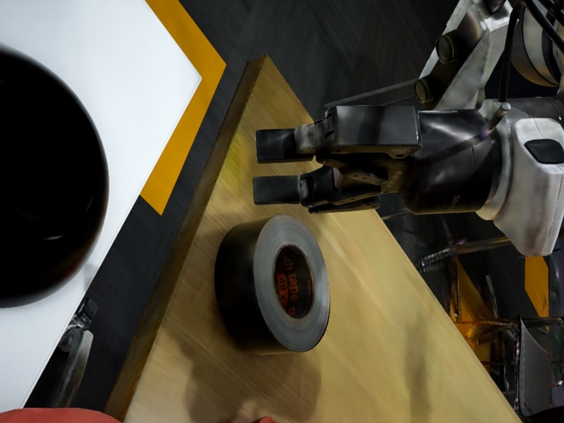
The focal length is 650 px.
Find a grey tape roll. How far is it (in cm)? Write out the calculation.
Position in the image: (253, 275)
Edges: (260, 218), (283, 353)
Size in pixels = sqrt((283 - 260)**2 + (353 - 218)**2) = 137 px
Actual size ~ 13.9 cm
Depth = focal length * actual size / size in pixels = 650 * 13.9 / 137 = 65.9 cm
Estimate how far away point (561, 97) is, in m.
0.47
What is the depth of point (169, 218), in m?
1.68
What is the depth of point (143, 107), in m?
0.61
